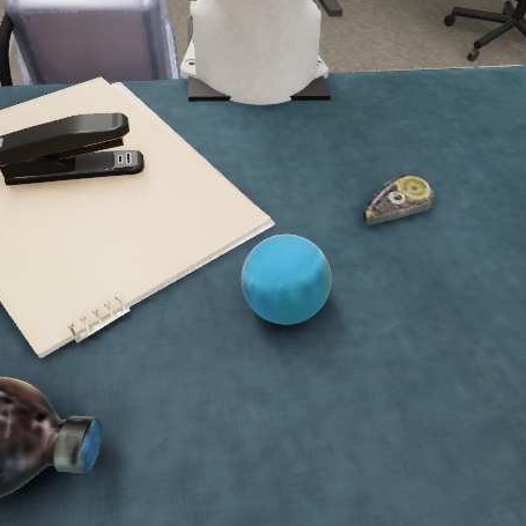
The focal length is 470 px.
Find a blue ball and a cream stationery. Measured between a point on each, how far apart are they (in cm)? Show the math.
Blue ball: pixel (269, 279), depth ~ 32.0 cm
Cream stationery: pixel (19, 242), depth ~ 38.6 cm
Offset across the image ~ 21.2 cm
Depth offset = 38.6 - 32.0 = 6.6 cm
Straight-line distance = sqrt(offset across the image**2 + depth offset**2) = sqrt(21.2**2 + 6.6**2) = 22.2 cm
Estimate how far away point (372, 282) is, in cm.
40.1
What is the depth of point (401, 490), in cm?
29.6
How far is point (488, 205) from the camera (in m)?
0.478
